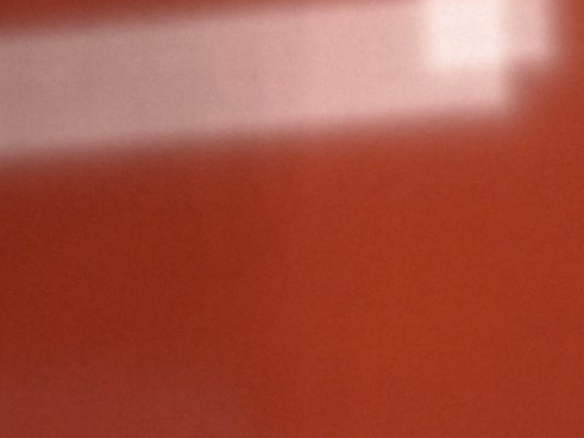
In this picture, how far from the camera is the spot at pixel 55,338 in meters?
0.074 m
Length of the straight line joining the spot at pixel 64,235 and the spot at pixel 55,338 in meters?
0.006 m
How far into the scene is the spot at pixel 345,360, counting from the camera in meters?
0.075 m
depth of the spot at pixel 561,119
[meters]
0.071 m
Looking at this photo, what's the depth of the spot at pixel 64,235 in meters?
0.072 m
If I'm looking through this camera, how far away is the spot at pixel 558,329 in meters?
0.075 m
